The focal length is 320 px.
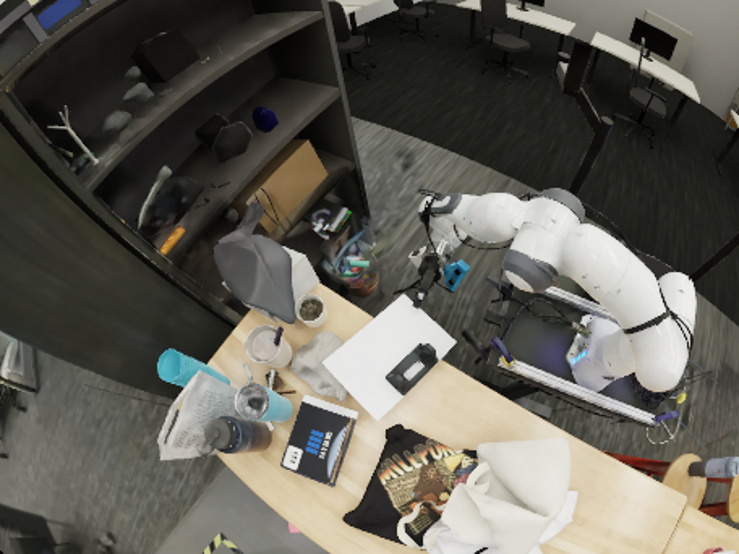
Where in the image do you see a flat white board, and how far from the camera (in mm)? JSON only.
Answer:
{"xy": [368, 366], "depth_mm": 786}

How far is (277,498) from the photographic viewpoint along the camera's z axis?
0.68 meters

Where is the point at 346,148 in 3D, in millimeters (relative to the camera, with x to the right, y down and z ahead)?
(-114, -615, 1447)

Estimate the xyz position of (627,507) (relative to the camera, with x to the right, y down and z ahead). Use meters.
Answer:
(0.713, 0.646, 0.515)

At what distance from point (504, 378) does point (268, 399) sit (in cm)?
148.5

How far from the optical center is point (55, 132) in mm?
631

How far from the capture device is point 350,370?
2.557 ft

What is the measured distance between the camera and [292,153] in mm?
1232

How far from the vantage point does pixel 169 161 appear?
1.11 m

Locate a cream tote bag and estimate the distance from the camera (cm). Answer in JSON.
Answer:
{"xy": [498, 507], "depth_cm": 44.8}

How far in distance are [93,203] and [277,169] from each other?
737mm

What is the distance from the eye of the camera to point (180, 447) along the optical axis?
55.8 centimetres

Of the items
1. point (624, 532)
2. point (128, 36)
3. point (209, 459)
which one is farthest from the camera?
point (209, 459)

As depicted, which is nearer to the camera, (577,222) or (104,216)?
(577,222)

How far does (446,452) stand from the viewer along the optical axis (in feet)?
2.13

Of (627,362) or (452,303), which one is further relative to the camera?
(452,303)

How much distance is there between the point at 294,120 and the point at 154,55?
580mm

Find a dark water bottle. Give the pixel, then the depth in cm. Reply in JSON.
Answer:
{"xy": [256, 438], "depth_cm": 66.8}

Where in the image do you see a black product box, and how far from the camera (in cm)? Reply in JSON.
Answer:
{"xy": [320, 451], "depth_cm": 68.0}

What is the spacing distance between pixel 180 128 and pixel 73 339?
2.980 feet

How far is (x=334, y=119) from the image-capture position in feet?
4.31
